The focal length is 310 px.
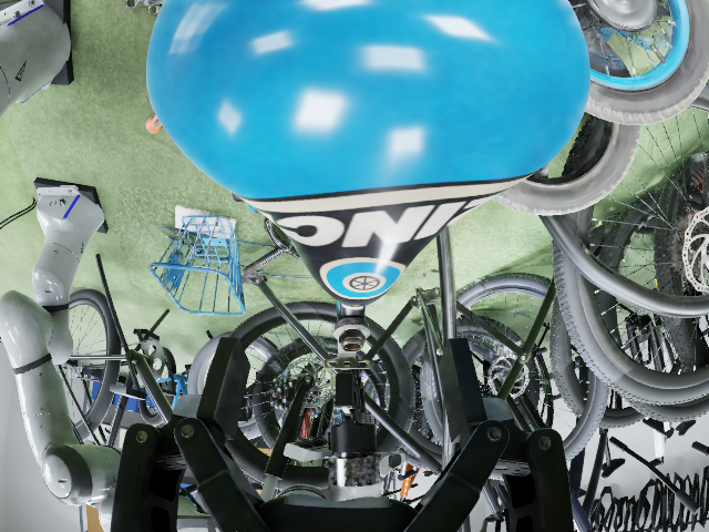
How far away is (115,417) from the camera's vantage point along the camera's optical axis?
0.69 meters

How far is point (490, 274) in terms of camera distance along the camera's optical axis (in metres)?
0.99

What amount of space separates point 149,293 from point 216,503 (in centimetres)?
121.0

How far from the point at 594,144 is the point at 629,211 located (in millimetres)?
391

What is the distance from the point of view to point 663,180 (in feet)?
1.85

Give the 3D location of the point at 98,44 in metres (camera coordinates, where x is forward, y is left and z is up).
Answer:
(0.286, 0.408, 0.352)

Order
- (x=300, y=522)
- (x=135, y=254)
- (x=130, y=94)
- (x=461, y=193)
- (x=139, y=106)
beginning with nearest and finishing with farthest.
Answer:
(x=300, y=522)
(x=461, y=193)
(x=130, y=94)
(x=139, y=106)
(x=135, y=254)

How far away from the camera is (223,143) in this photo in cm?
6.8

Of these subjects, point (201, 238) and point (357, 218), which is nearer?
point (357, 218)

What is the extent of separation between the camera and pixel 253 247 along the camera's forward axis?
0.80 metres

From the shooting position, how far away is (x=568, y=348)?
0.69m

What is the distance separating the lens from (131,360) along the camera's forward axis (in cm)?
74.3

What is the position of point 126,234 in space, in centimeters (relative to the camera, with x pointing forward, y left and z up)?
(70.7, 63.4, 8.8)

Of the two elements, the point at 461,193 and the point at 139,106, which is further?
the point at 139,106

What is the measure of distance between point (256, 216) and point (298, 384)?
46.9 cm

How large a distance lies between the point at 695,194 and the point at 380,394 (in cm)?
146.2

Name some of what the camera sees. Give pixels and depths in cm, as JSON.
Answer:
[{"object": "loose grey tyre", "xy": [595, 173], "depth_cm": 36.4}, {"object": "parked bicycle", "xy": [94, 413], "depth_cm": 68.7}, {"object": "blue rimmed small wheel", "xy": [661, 91], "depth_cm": 19.9}, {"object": "blue wire basket", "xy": [174, 261], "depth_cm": 67.4}, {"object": "large bicycle wheel", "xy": [577, 307], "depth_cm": 47.7}]

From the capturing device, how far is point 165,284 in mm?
652
